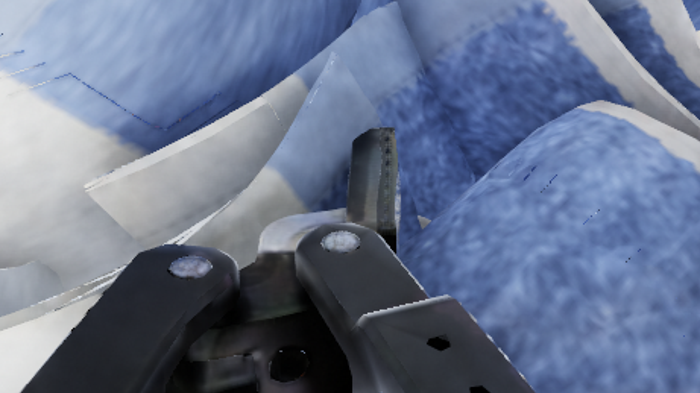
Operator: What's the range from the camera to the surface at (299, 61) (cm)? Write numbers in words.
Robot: eighteen centimetres
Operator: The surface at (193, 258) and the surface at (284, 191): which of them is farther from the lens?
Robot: the surface at (284, 191)
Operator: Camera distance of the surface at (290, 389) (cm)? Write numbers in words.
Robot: thirteen centimetres
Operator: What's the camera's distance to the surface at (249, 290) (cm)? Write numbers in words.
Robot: thirteen centimetres
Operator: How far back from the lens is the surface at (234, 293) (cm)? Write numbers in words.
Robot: twelve centimetres
